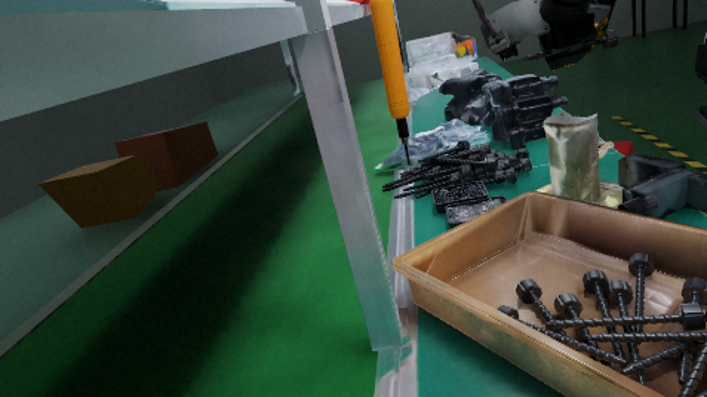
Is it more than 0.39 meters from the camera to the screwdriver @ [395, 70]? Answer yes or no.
Yes
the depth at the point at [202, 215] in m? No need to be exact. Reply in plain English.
Along the camera's viewing axis, the point at [202, 215] is 1.20 meters out.
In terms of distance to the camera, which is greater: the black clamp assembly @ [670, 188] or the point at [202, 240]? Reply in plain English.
Between the black clamp assembly @ [670, 188] and the point at [202, 240], the one lying at greater depth is the point at [202, 240].
